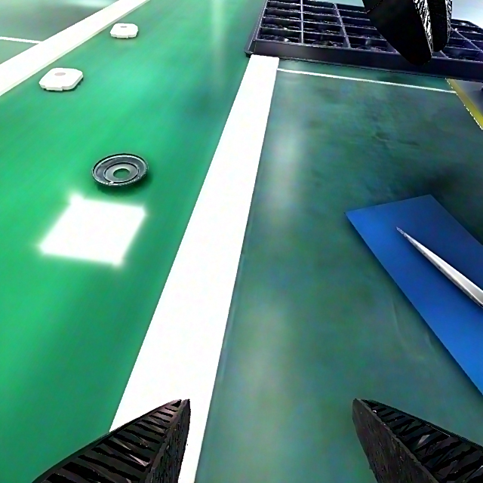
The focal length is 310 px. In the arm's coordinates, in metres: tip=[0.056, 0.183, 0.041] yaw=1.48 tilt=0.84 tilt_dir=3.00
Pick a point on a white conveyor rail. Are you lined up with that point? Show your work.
White conveyor rail: at (208, 271)
Where the gripper would land if lowered vertically: (260, 420)
Error right in the image ≈ -0.031 m
Error up in the image ≈ 0.083 m
Image right, in the arm's axes = (cos(yaw), sin(yaw)) = (cos(1.48), sin(1.48)) = (0.091, 0.996)
Image up, in the arm's axes = (-sin(yaw), cos(yaw)) = (-0.996, 0.091)
Move = error right · image right + error up · image up = -0.031 · (0.091, 0.996) + 0.083 · (-0.996, 0.091) = (-0.085, -0.023) m
New position = tip + move = (0.056, 0.183) + (-0.085, -0.023) = (-0.029, 0.160) m
Distance to move = √((-0.085)² + (-0.023)²) = 0.088 m
Lined up (within 0.02 m)? 0.088 ≥ 0.02, so no
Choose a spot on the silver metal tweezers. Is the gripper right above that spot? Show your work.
Silver metal tweezers: at (453, 275)
Where the gripper would land if lowered vertically: (260, 420)
Error right in the image ≈ 0.126 m
Error up in the image ≈ 0.082 m
Image right, in the arm's axes = (cos(yaw), sin(yaw)) = (cos(1.48), sin(1.48)) = (0.091, 0.996)
Image up, in the arm's axes = (-sin(yaw), cos(yaw)) = (-0.996, 0.091)
Move = error right · image right + error up · image up = 0.126 · (0.091, 0.996) + 0.082 · (-0.996, 0.091) = (-0.070, 0.133) m
New position = tip + move = (0.056, 0.183) + (-0.070, 0.133) = (-0.014, 0.316) m
Distance to move = √((-0.070)² + 0.133²) = 0.150 m
Lined up (within 0.02 m)? 0.150 ≥ 0.02, so no
